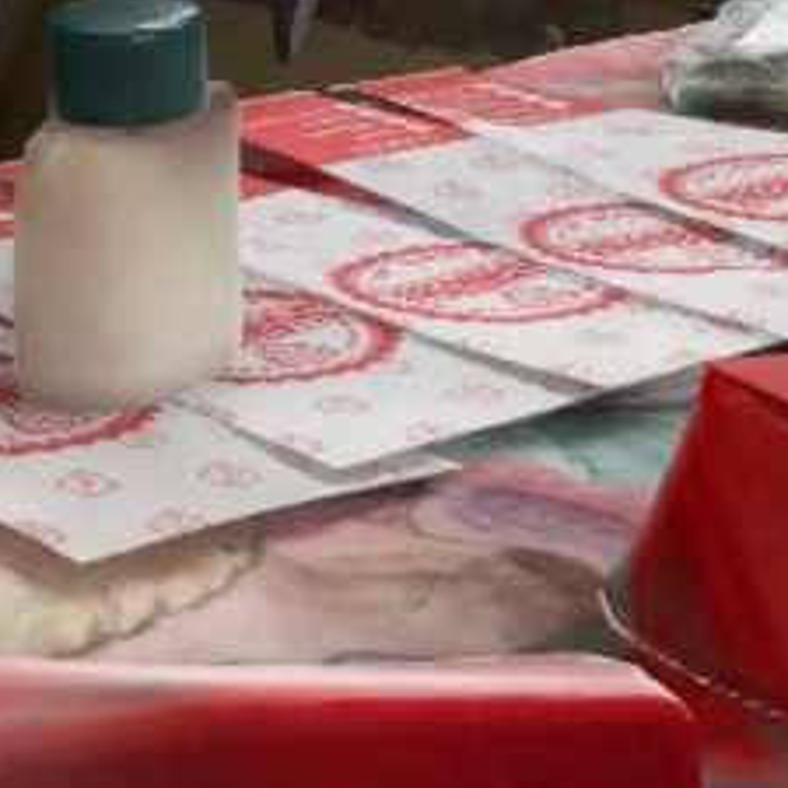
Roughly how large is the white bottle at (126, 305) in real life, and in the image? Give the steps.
Physical size ≈ 6.4 cm
Opposite edges: (126, 129), (126, 408)
Size in pixels = 408 − 129 = 279 px
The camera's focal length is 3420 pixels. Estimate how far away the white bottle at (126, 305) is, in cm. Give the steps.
Distance from the camera = focal length × physical size ÷ size in pixels = 3420 × 6.4 ÷ 279 = 78.5 cm
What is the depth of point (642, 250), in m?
0.88
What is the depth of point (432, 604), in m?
0.68
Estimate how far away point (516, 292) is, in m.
0.85
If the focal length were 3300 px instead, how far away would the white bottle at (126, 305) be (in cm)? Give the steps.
Distance from the camera = focal length × physical size ÷ size in pixels = 3300 × 6.4 ÷ 279 = 75.7 cm
